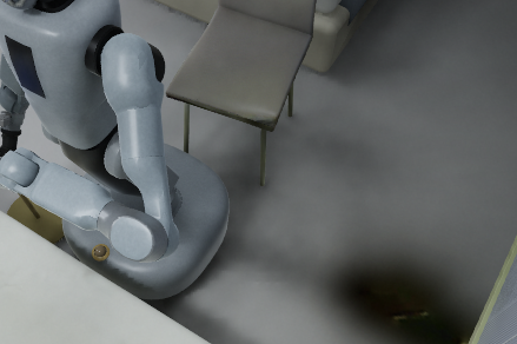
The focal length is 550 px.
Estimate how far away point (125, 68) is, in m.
1.03
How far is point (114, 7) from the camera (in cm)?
108.6
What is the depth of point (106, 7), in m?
1.07
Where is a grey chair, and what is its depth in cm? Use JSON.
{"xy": [262, 77], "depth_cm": 198.2}
